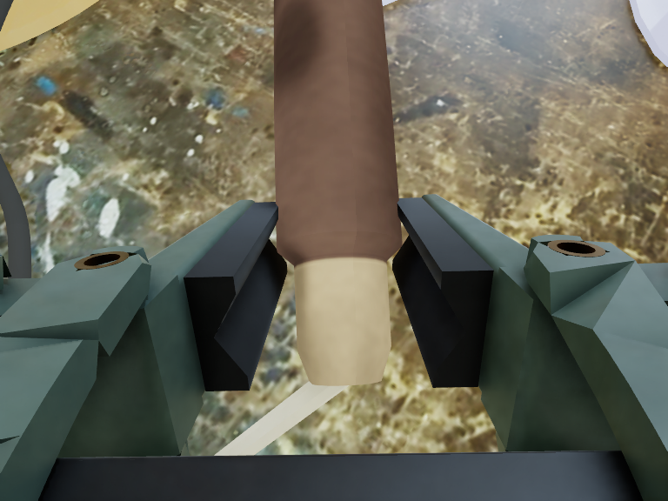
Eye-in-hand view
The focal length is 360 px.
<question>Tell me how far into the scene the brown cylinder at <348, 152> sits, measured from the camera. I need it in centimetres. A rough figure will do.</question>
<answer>9</answer>
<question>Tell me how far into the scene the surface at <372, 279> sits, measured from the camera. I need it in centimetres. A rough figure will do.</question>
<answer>9</answer>
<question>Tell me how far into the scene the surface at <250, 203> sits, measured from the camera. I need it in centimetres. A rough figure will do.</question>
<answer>10</answer>
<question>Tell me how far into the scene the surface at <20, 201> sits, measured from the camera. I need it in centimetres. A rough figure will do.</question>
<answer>19</answer>
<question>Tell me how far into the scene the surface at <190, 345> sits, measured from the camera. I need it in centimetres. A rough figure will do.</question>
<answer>6</answer>
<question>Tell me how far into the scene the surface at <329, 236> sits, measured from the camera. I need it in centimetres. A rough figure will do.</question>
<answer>8</answer>
